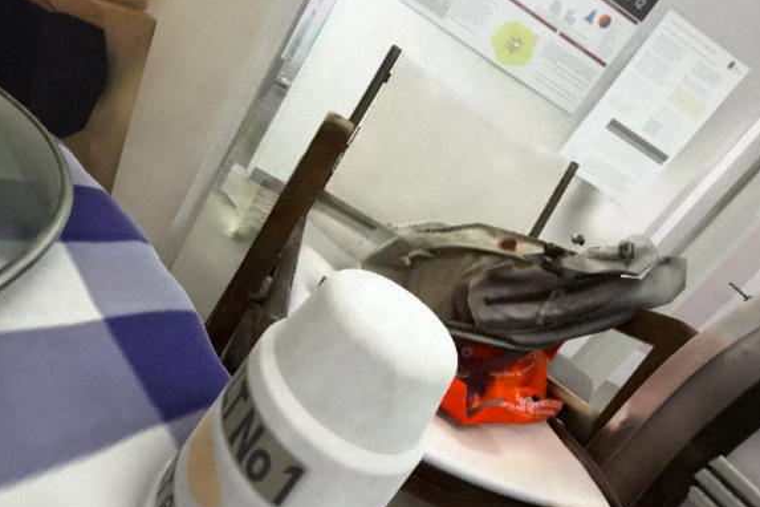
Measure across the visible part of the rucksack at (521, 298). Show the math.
Real size ≈ 16.3 cm
Edges: (518, 350), (525, 235)
Size in the image = √((525 − 518)² + (350 − 235)²) = 115 px
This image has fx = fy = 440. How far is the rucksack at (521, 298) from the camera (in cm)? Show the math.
Distance from the camera = focal length × real size / size in the image = 440 × 16.3 / 115 = 62.4 cm
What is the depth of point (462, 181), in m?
0.896
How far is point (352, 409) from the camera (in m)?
0.069
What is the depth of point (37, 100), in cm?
45.6
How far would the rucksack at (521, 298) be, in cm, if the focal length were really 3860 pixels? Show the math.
Distance from the camera = focal length × real size / size in the image = 3860 × 16.3 / 115 = 547.1 cm
